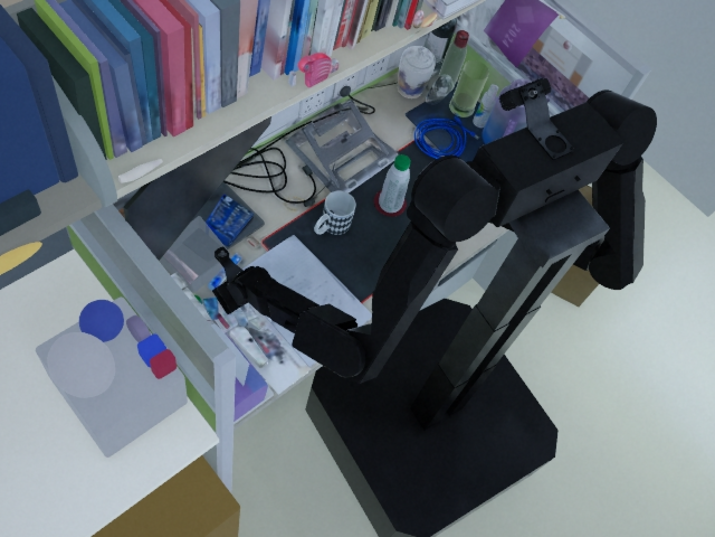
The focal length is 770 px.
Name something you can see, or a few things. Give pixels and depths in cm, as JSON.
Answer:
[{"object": "grey metal laptop stand", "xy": [330, 156], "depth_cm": 207.7}, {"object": "standing book", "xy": [149, 58], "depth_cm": 127.9}]

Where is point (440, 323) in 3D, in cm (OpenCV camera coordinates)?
(27.0, 17.9, 249.4)

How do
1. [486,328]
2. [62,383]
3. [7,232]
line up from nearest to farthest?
[7,232] → [62,383] → [486,328]

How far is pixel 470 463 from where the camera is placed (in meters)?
2.278

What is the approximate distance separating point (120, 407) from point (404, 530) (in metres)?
0.972

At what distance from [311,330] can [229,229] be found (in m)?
0.519

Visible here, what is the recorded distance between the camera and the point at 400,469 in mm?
2238

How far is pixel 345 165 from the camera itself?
2118mm

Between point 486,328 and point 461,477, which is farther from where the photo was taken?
point 461,477

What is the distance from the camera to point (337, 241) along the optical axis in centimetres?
199.5

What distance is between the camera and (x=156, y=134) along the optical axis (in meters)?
1.447

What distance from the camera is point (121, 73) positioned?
125.7 cm

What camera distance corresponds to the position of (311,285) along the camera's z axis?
1.912m

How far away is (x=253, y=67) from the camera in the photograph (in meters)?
1.550

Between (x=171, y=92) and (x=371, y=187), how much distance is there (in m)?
0.828

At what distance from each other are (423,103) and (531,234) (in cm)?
95.2

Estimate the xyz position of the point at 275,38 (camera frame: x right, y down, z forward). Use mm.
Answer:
(-160, -446, 1495)

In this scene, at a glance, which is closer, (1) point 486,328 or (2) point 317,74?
(2) point 317,74
